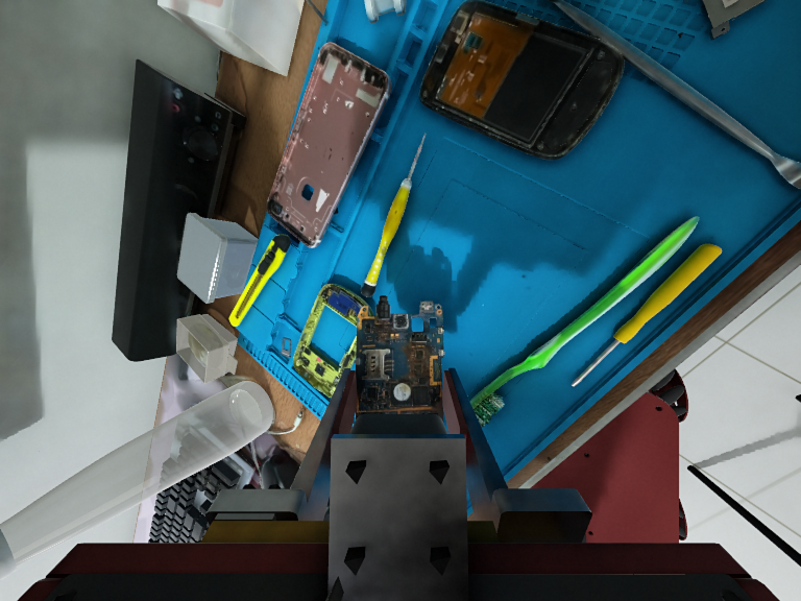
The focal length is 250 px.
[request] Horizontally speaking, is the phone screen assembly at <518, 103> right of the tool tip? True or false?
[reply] True
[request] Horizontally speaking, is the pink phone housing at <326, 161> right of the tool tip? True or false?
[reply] False
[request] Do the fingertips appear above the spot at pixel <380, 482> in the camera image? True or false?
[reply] True.
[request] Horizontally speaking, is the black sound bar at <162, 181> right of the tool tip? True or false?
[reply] False
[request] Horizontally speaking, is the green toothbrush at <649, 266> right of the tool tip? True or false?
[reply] True
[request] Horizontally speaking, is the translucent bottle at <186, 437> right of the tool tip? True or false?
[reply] False
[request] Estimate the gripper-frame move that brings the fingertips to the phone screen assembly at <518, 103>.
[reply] The TCP reaches the phone screen assembly at <518, 103> after a tool-frame translation of 71 mm to the right, 159 mm up and 58 mm forward.
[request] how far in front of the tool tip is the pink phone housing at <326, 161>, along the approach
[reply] Moving straight along its axis, the tool tip reaches the level of the pink phone housing at <326, 161> after 104 mm.
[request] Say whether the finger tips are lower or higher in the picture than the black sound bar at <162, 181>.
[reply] The finger tips are lower in the picture.
